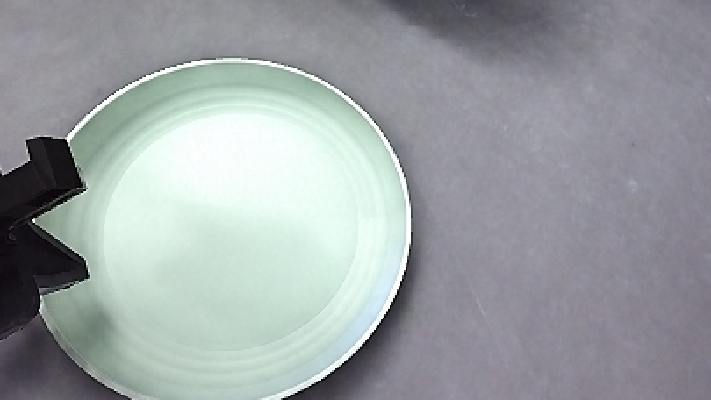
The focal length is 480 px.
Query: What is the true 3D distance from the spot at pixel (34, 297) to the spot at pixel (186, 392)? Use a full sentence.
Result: The direct distance between the spot at pixel (34, 297) and the spot at pixel (186, 392) works out to 10.7 cm.
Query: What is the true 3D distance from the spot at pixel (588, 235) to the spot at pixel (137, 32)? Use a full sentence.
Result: The direct distance between the spot at pixel (588, 235) and the spot at pixel (137, 32) works out to 34.8 cm.
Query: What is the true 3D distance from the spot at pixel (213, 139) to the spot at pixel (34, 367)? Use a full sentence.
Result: The direct distance between the spot at pixel (213, 139) and the spot at pixel (34, 367) works out to 14.1 cm.
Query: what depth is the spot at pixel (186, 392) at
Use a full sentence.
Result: Relative to the camera, the spot at pixel (186, 392) sits at a depth of 25.6 cm.
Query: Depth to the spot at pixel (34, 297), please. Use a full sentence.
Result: Seen from the camera, the spot at pixel (34, 297) lies at a depth of 17.0 cm.
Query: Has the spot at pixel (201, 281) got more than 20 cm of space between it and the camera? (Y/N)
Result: Y
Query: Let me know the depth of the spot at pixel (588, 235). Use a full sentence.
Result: In this image, the depth of the spot at pixel (588, 235) is roughly 34.9 cm.
